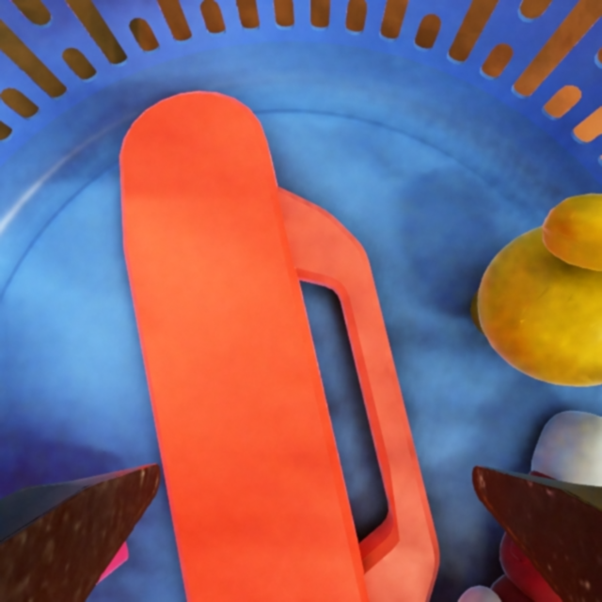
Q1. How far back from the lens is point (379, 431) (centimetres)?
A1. 14.9 cm

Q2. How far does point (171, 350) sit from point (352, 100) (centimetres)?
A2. 15.8 cm

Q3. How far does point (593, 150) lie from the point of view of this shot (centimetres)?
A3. 15.1 cm

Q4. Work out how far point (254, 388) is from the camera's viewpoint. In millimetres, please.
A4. 149 mm

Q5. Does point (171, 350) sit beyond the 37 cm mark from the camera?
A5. No

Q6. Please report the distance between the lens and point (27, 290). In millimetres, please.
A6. 182 mm

